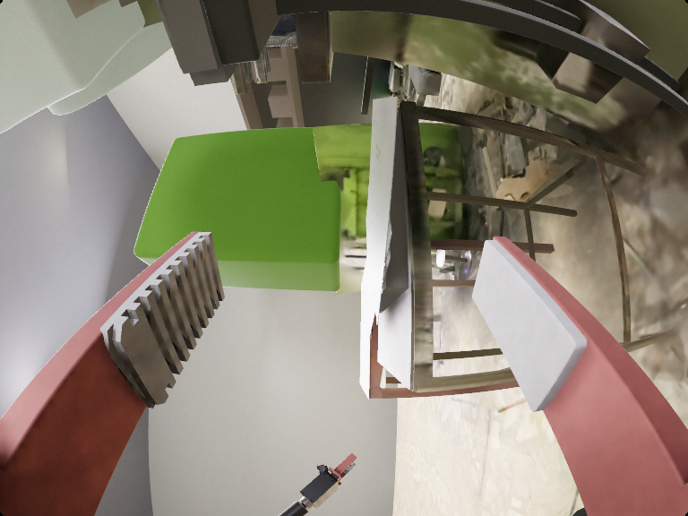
Q: What up/down adjustment of the end effector, in its own frame, centers it on pixel 390,130, in cm?
A: up 2.7
Q: Is the grey metal plate near 387,107 positioned less than 11 centimeters from the arm's fingertips? Return a boolean.
A: False
Q: What's the distance between the gripper's fingertips and pixel 201,20, in cm?
A: 19.2
Q: So is pixel 386,186 left of the fingers, or right of them?
A: right
Q: how far left-right is pixel 390,130 relative to the hand
I need it in cm.
A: right 4.0
Q: What's the remaining forward stroke to pixel 390,130, in cm?
A: 23.8
